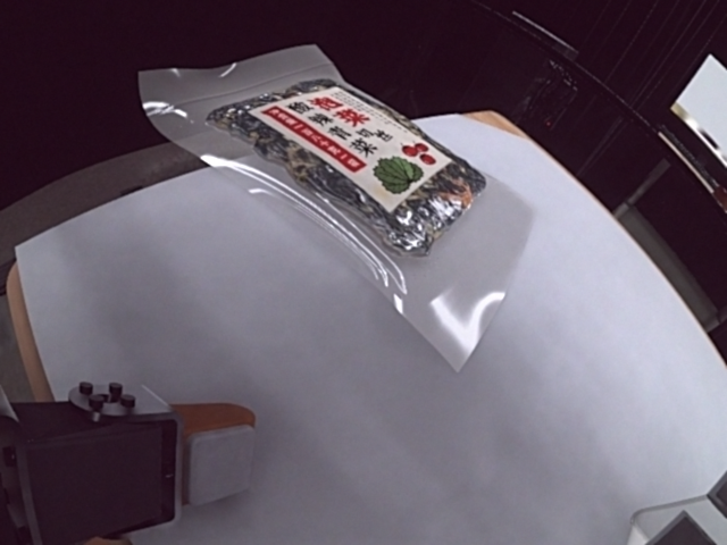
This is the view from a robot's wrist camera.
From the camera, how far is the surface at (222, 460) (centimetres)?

8.3 cm

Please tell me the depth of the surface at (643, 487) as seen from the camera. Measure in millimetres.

152 mm

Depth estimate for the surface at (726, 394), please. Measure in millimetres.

255 mm

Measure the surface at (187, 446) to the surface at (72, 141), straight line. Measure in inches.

49.9 in

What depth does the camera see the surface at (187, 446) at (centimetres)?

7.5 cm

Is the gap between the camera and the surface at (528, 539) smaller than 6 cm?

Nope

